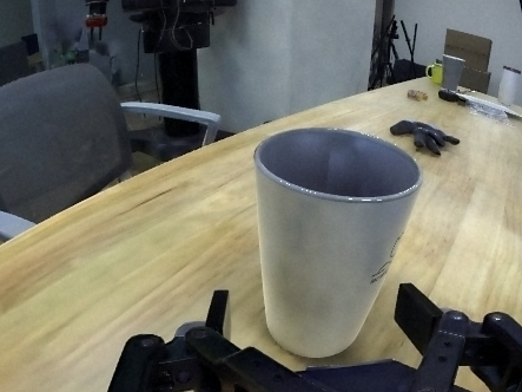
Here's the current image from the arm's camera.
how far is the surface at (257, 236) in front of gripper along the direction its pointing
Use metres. 0.144 m along the approach axis.
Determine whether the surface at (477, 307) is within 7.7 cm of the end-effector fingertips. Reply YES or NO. NO
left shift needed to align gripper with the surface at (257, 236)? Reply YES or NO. YES
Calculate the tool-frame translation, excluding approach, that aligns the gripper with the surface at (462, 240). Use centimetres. It's 19.2 cm to the right and 1.2 cm down in the gripper's frame.
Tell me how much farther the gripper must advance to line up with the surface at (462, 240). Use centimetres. Still 13.2 cm.
